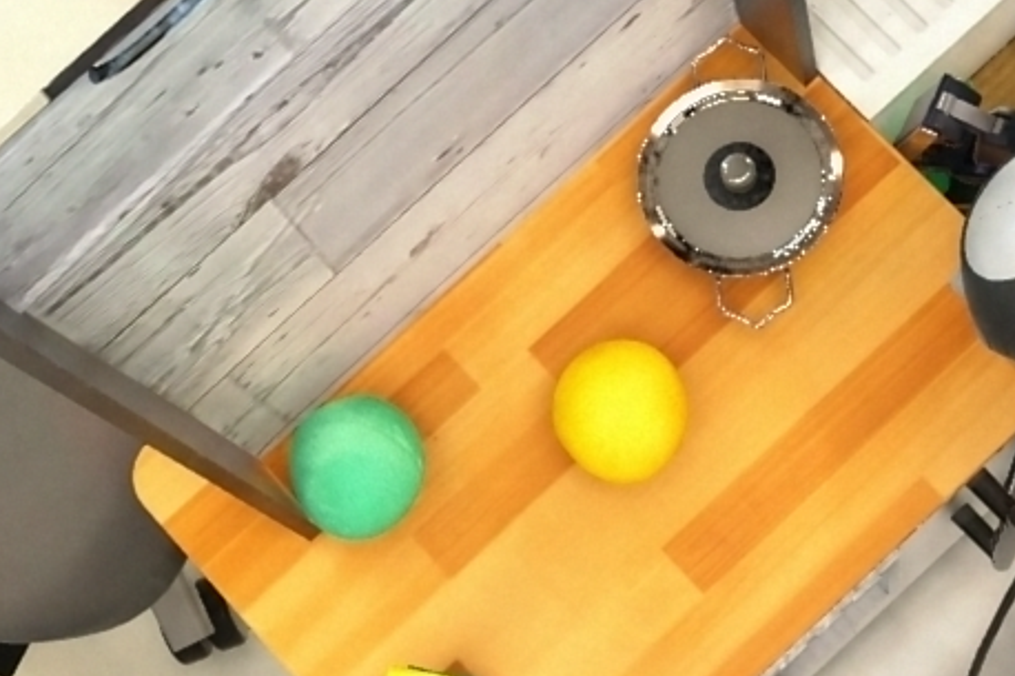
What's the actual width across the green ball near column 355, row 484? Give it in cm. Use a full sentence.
A grasp on the green ball near column 355, row 484 requires a jaw opening of about 6.6 cm.
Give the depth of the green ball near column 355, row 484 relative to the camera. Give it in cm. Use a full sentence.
The picture puts the green ball near column 355, row 484 at a depth of 102.7 cm.
